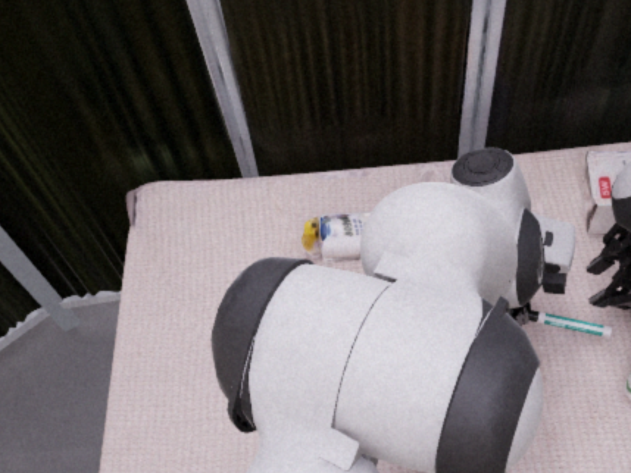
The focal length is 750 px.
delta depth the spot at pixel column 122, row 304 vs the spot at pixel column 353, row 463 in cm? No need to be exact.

77 cm

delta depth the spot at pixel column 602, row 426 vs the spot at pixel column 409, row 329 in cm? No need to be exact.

59 cm

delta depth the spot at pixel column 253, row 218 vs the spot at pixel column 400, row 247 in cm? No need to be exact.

78 cm

